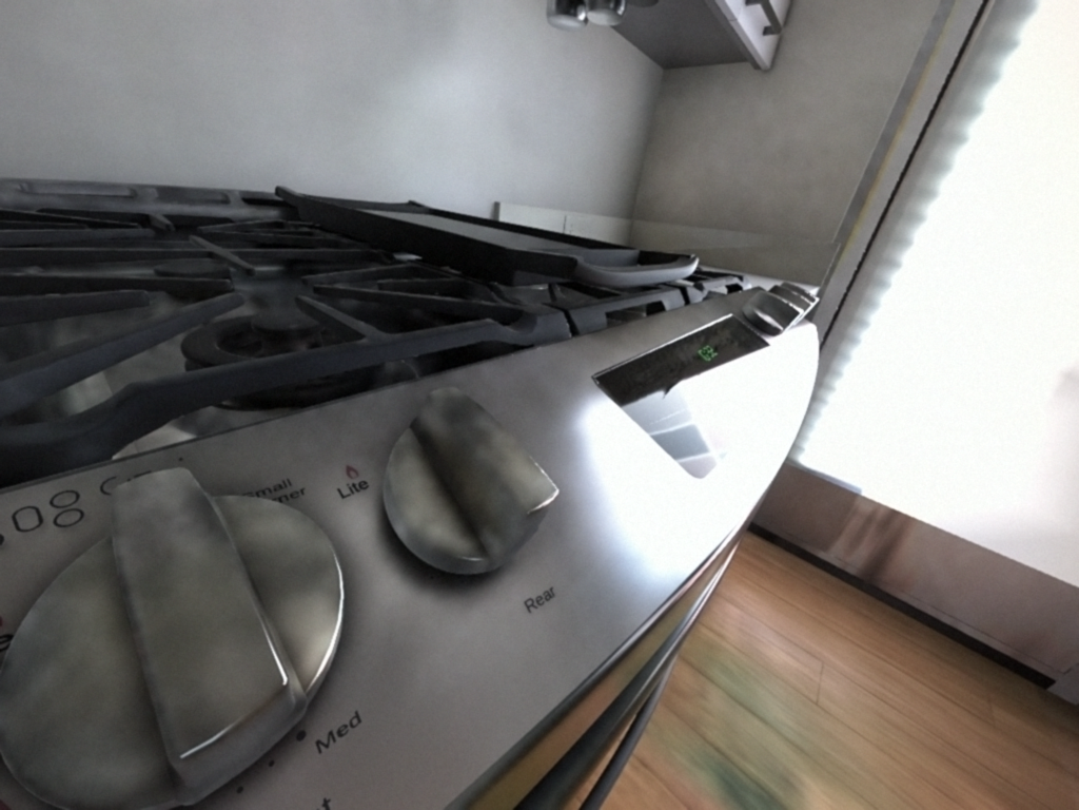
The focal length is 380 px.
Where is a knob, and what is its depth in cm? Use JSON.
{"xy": [773, 322], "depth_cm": 43.4}
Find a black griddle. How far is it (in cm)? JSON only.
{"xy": [446, 236], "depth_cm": 32.8}
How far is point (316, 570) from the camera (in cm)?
8.8
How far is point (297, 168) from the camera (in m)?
0.597
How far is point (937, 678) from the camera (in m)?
1.041
